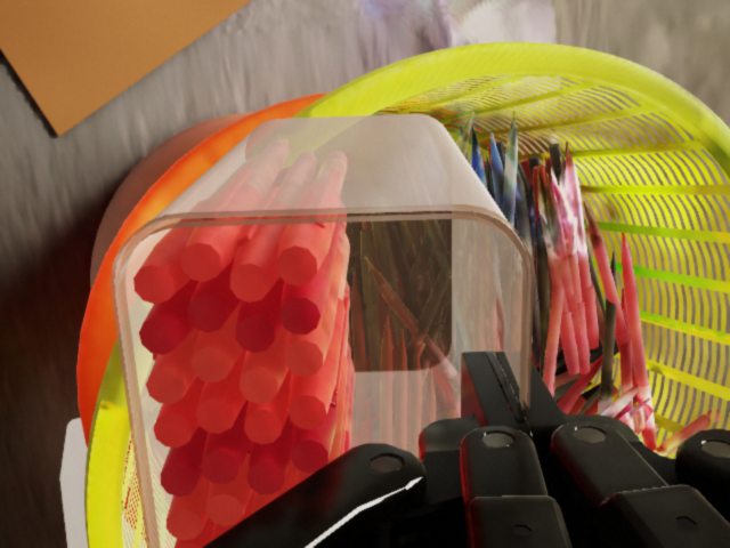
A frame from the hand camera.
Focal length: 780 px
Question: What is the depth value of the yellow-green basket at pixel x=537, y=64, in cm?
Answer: Around 35.1 cm.

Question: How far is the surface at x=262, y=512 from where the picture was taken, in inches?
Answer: Roughly 4.2 in from the viewpoint.

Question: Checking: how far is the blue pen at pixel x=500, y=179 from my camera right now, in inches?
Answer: Estimated at 18.6 in.

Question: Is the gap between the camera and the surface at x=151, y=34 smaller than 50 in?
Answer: yes

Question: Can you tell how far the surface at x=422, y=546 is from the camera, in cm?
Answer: Looks like 11.7 cm.

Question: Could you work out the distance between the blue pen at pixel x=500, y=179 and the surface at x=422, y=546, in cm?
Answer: The distance is about 37.6 cm.

